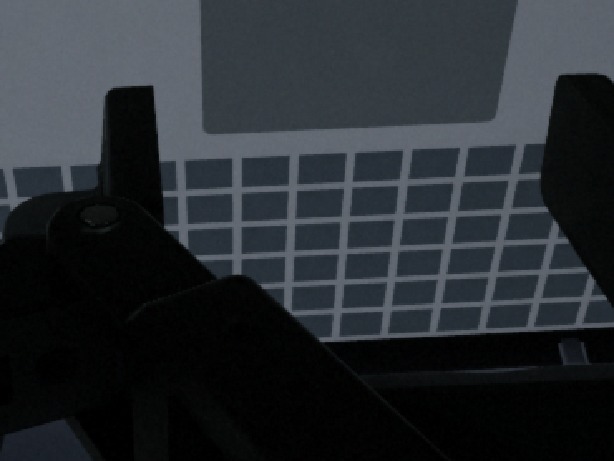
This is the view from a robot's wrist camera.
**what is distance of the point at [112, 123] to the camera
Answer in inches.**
approximately 5.8in

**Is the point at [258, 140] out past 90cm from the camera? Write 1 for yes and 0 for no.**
0

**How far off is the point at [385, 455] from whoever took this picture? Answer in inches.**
approximately 3.3in

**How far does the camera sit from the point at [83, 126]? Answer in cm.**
approximately 45.7cm

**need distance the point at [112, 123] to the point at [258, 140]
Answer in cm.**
approximately 32.6cm

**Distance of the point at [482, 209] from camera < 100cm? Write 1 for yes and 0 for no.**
1

